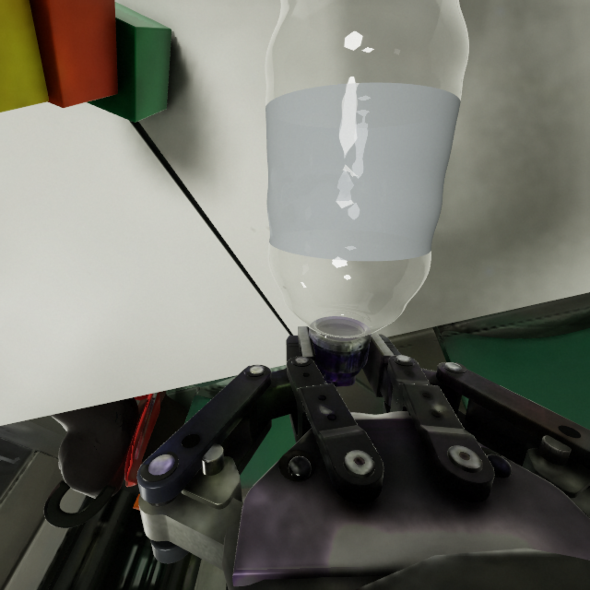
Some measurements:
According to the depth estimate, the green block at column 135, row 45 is 164 mm from the camera.
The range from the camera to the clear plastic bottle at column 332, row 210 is 94 mm.
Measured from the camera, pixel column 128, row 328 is 423 mm away.
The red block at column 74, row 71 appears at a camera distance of 142 mm.
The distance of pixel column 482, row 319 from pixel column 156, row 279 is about 846 mm.
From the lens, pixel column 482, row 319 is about 816 mm away.
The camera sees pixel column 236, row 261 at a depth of 327 mm.
